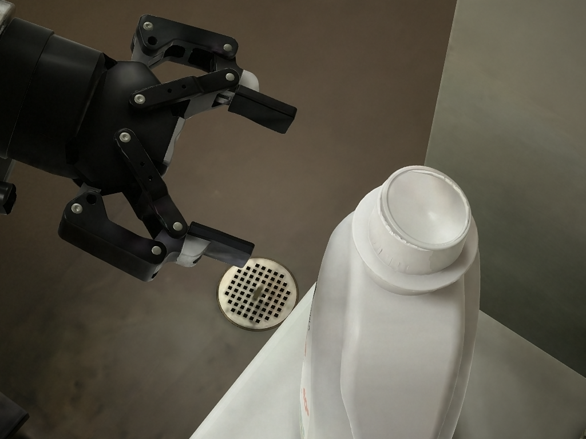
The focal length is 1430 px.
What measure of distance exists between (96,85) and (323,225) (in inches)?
63.30

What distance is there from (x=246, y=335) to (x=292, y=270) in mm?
137

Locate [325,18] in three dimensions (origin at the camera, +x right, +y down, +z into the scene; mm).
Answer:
(59, -365, 2583)

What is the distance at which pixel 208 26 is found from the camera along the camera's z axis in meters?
2.569

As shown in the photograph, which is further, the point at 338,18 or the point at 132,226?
the point at 338,18

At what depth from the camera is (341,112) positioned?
2490 millimetres

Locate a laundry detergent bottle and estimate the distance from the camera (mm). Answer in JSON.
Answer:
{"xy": [385, 309], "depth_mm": 817}

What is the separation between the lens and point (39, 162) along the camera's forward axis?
776mm

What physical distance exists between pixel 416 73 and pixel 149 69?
5.764ft

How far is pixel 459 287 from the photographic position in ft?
2.716

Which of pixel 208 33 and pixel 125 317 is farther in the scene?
pixel 125 317

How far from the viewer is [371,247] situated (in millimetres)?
804

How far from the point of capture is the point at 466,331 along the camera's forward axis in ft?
2.841

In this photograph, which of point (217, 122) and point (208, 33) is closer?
point (208, 33)

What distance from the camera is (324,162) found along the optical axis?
244.3 centimetres

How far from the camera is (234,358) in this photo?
7.452ft

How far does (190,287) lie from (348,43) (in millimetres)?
555

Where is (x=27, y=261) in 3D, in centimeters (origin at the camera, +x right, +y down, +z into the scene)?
(-43.7, 6.9, 234.4)
